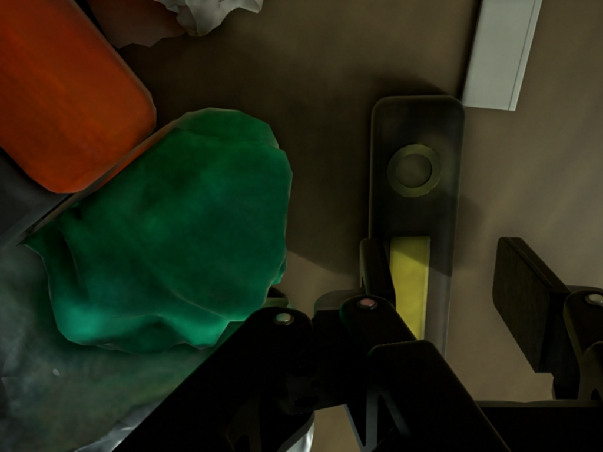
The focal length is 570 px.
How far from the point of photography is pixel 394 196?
6.28 inches

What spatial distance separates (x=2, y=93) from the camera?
106 millimetres

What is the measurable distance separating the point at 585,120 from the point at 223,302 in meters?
0.11

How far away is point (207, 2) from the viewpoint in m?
0.14

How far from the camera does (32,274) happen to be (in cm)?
16.1

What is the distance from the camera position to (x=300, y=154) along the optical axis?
0.544ft

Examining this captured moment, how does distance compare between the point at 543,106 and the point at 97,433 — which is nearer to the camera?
the point at 97,433

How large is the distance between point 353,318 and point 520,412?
0.121 feet

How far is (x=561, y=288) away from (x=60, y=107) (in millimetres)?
115

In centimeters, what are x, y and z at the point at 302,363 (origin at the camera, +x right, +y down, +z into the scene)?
(0.0, 2.8, 11.7)

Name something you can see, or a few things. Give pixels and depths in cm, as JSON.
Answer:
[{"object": "memory stick", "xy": [484, 89], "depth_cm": 15.6}, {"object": "green toy", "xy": [149, 251], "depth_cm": 13.2}]

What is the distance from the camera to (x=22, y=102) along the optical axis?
0.348ft

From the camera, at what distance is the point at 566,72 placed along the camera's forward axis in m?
0.16

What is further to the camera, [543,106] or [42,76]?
[543,106]

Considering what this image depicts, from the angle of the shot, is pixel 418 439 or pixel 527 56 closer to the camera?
pixel 418 439

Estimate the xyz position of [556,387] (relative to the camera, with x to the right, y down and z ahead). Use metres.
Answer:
(0.058, 0.037, 0.129)

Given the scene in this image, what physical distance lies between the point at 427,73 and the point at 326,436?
13.1 centimetres

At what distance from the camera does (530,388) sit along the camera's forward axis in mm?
197
